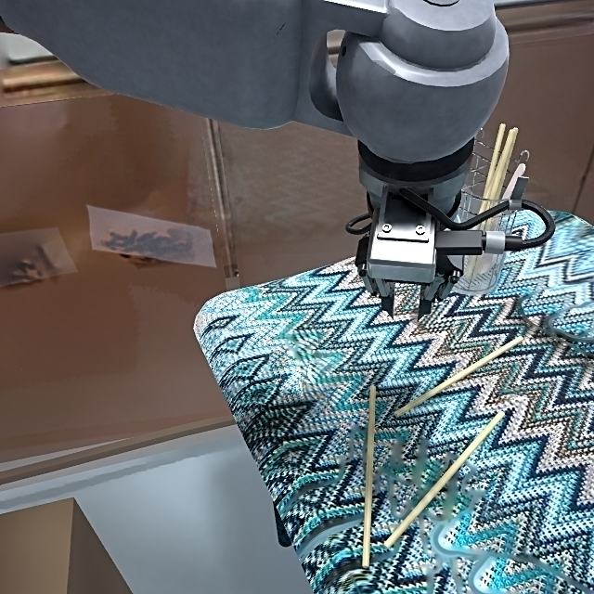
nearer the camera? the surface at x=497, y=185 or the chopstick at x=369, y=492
chopstick at x=369, y=492
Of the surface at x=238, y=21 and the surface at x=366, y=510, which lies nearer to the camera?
surface at x=238, y=21
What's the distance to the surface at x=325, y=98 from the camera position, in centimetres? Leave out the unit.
33.9
